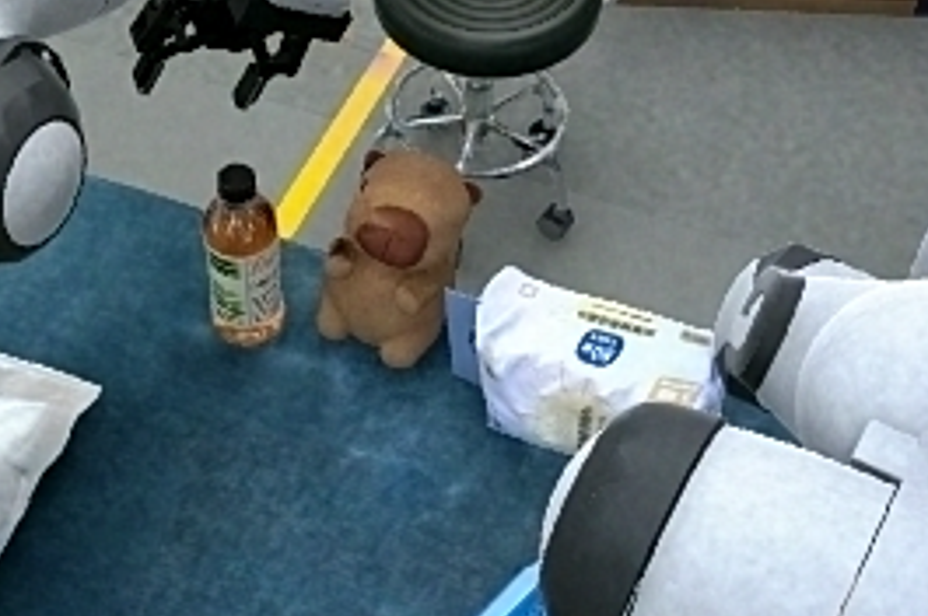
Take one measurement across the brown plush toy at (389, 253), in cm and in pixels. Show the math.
Real size ≈ 10.4 cm
Edge pixels: (340, 237), (454, 275)
Size in the image = √((454 - 340)² + (275 - 237)²) = 120 px
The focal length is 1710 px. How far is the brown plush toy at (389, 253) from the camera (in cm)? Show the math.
Distance from the camera = focal length · real size / size in the image = 1710 · 10.4 / 120 = 148.2 cm
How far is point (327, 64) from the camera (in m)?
2.80
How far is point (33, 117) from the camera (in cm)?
86.1
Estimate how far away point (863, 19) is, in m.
2.83
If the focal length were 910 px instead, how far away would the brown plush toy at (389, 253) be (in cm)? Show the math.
Distance from the camera = focal length · real size / size in the image = 910 · 10.4 / 120 = 78.9 cm
